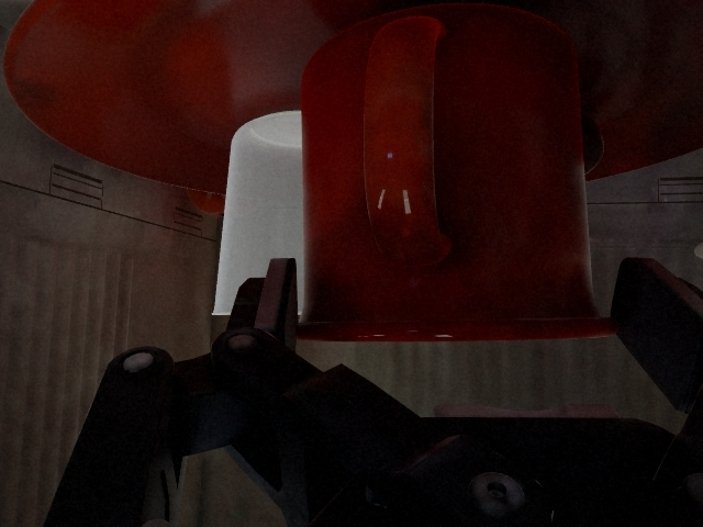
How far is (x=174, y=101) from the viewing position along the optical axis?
0.231 m

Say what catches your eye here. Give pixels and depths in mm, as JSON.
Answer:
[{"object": "red cup", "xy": [414, 126], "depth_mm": 106}]

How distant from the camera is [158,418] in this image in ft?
0.302

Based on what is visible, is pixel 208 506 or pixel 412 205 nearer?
pixel 412 205

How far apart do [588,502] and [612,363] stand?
0.278 meters

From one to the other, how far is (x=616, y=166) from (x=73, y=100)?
0.236 meters

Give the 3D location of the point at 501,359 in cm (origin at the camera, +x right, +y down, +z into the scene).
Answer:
(8.8, 5.7, 34.8)

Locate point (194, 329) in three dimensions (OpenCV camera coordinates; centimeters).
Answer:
(-10.0, 4.3, 37.1)

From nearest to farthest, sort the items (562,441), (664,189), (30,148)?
(562,441), (30,148), (664,189)

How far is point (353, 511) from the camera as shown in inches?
3.05

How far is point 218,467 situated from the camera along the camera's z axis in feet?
1.235

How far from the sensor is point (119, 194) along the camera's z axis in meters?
0.291

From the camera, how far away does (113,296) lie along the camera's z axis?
0.971 feet

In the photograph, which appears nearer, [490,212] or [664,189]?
[490,212]

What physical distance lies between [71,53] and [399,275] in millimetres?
114

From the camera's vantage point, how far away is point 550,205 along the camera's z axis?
0.140 m

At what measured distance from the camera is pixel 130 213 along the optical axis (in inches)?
11.84

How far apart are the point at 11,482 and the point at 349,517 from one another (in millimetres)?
217
